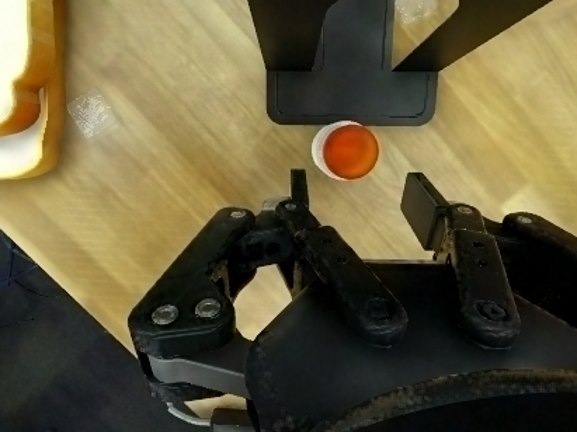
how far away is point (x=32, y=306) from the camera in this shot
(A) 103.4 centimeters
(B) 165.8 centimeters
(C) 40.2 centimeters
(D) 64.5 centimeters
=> A
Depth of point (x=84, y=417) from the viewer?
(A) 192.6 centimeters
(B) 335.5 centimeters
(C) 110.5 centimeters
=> C
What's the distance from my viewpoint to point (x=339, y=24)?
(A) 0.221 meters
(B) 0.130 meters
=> A
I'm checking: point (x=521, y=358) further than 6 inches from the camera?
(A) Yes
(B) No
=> B
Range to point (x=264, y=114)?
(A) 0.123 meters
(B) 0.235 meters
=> B
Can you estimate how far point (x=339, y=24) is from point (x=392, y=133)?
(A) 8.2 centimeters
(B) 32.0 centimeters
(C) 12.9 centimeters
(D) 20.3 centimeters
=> A
